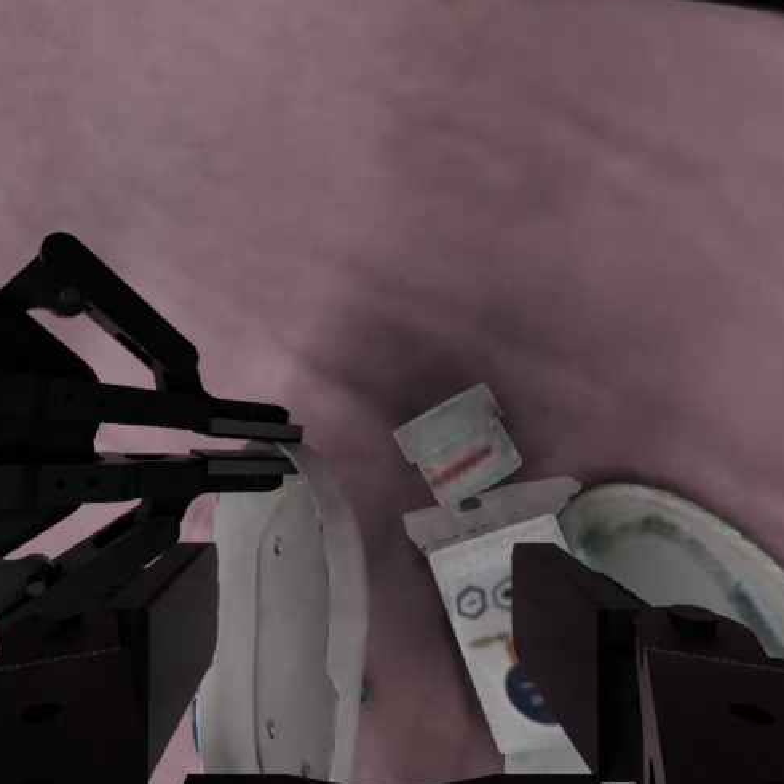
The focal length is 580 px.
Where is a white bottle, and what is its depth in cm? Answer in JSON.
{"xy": [449, 479], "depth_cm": 28.4}
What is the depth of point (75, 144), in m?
0.450
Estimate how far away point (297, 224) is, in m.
0.380
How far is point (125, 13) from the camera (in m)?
0.450
